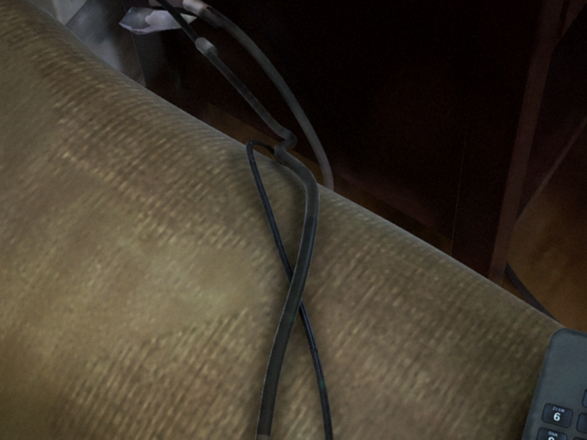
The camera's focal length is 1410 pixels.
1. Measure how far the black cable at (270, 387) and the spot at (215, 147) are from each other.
Approximately 0.142 meters.
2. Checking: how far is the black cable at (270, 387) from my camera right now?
Approximately 0.554 meters.
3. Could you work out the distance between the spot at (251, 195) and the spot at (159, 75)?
Approximately 0.710 meters.
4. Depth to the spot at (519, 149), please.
Approximately 1.052 meters.
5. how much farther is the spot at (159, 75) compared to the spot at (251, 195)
Approximately 0.691 meters.
